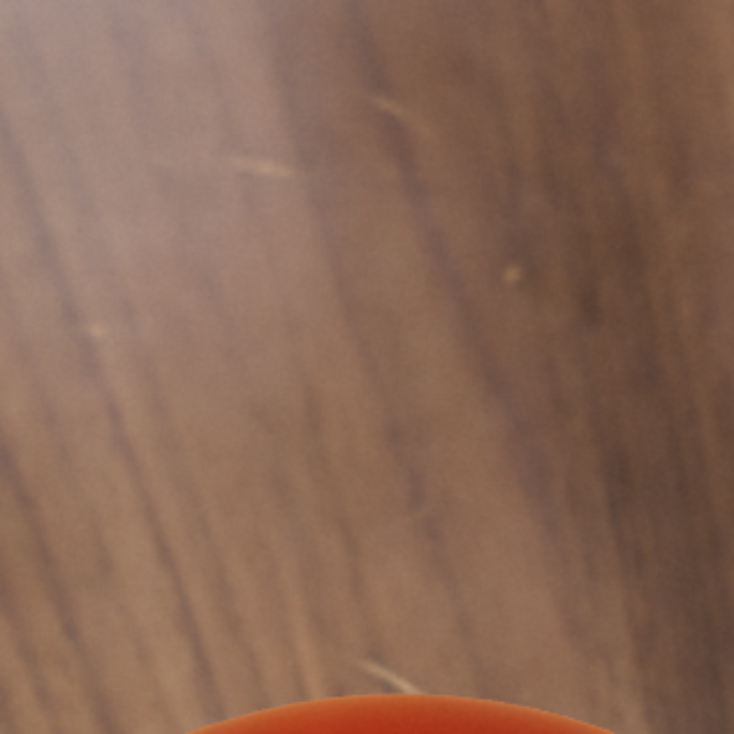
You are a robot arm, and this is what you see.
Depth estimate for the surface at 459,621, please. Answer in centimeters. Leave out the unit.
20.8
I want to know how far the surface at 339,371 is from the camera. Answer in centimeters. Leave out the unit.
19.6
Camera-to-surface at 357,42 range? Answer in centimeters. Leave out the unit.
18.1
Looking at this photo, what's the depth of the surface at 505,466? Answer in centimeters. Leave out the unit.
19.9
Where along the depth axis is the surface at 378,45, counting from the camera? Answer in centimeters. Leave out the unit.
18.1
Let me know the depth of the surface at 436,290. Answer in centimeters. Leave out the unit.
19.1
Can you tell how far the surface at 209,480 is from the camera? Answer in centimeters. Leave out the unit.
20.2
